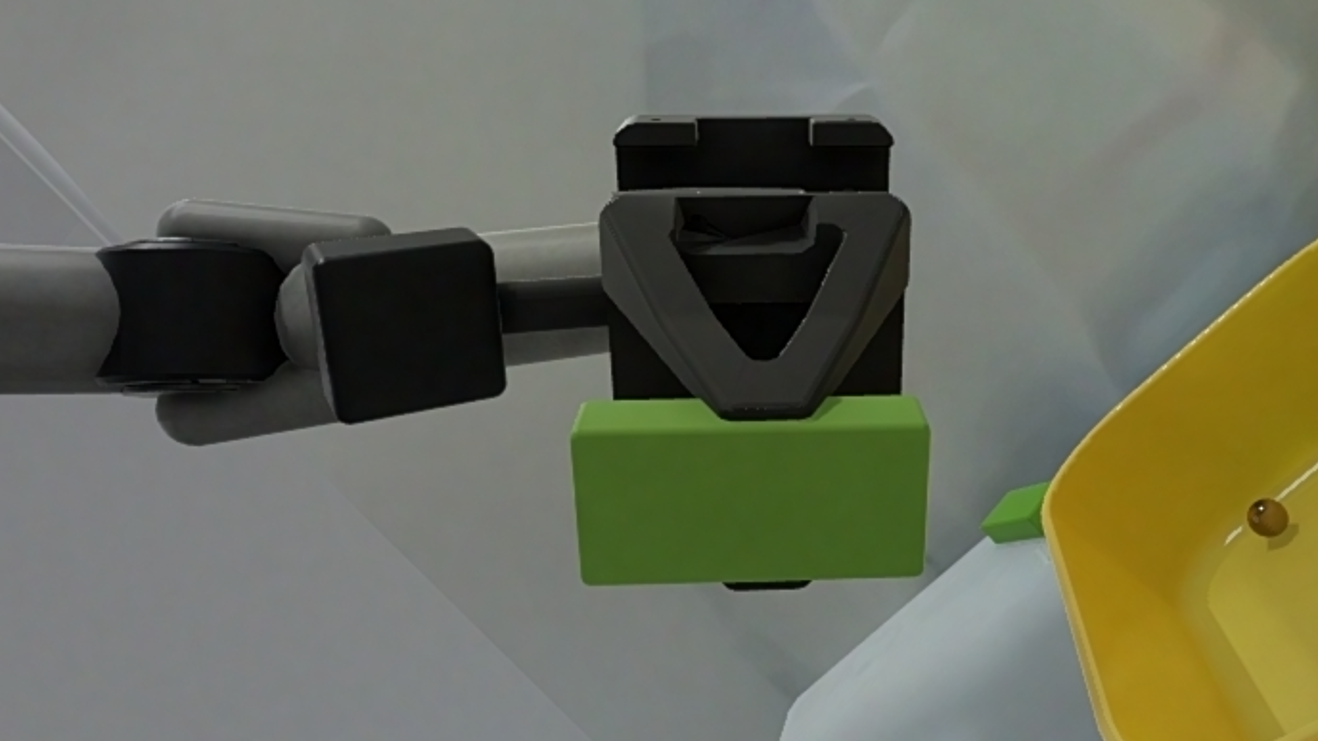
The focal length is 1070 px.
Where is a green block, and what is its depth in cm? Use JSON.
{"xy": [849, 496], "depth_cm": 17.7}
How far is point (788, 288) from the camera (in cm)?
22.9
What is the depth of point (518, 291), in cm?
27.6
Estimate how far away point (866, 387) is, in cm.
25.4
